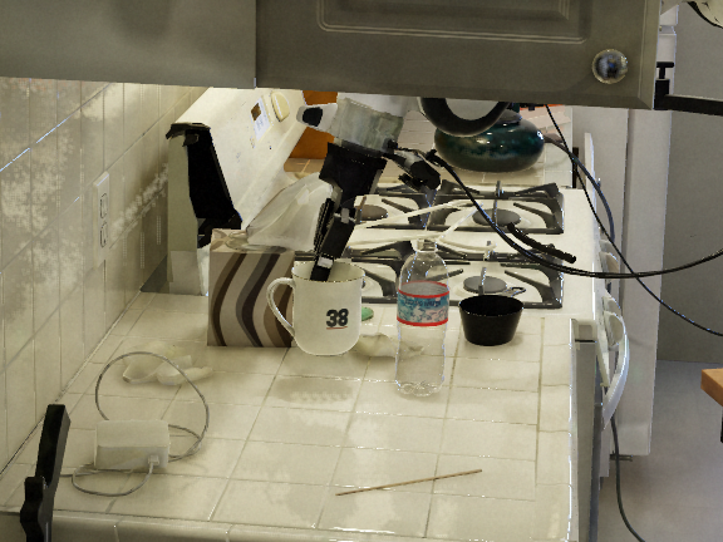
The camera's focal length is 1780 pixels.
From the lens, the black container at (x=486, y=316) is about 2.37 m away.
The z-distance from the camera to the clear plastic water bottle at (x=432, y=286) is 2.16 m.
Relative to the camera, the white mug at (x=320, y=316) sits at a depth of 2.14 m.
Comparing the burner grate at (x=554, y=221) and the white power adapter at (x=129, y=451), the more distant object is the burner grate.
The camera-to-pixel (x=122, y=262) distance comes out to 2.47 m.
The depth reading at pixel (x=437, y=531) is 1.84 m.
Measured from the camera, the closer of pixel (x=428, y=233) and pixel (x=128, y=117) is pixel (x=128, y=117).
